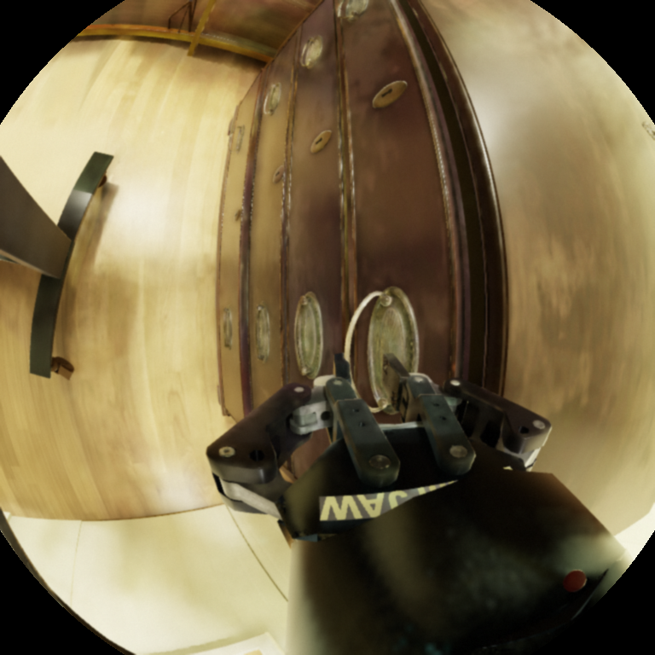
Prompt: From the camera's point of view, is the dresser drawer at (242, 405) more than 1000 mm away?
Response: no

Prompt: Quick one: depth of the spot at (477, 286)?
Response: about 152 mm

Prompt: Is the spot at (178, 366) less than 500 mm away from where the picture was taken?
Response: no

Prompt: From this vantage point, how far off is the spot at (44, 331)?
Response: about 383 mm

Prompt: Along the viewing direction, how far away is the spot at (454, 477)?
Response: about 64 mm

Prompt: what is distance of the spot at (559, 229) to the camera
Response: about 115 mm

